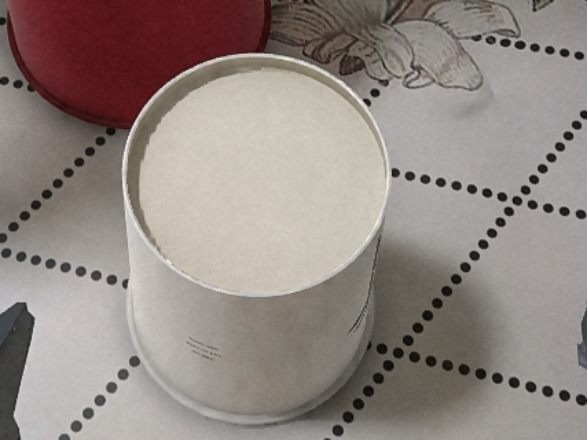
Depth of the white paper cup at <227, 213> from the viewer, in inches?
6.1 inches
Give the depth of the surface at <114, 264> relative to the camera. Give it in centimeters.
23.8 centimeters
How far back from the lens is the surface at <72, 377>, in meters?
0.225 meters
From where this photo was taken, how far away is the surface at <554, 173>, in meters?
0.260 meters
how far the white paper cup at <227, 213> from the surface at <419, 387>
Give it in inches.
4.1 inches
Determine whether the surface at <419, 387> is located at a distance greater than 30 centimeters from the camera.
no
